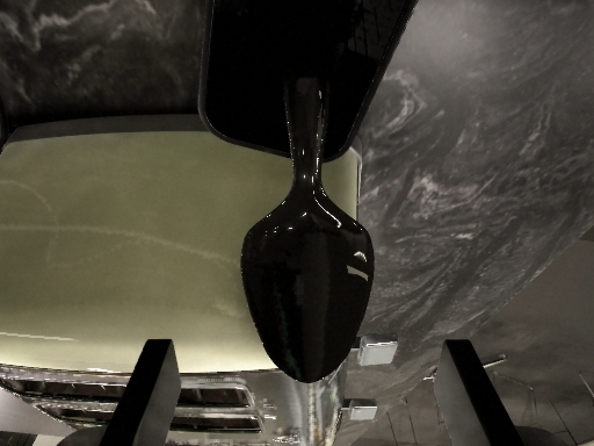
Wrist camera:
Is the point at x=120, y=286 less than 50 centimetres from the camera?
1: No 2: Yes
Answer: 2
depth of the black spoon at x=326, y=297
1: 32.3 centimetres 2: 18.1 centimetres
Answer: 2
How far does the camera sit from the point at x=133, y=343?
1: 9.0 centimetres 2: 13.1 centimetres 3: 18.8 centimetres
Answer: 3
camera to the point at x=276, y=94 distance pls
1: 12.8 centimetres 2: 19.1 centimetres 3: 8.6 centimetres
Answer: 2
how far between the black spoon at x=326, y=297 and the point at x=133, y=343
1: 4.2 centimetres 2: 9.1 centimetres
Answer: 2
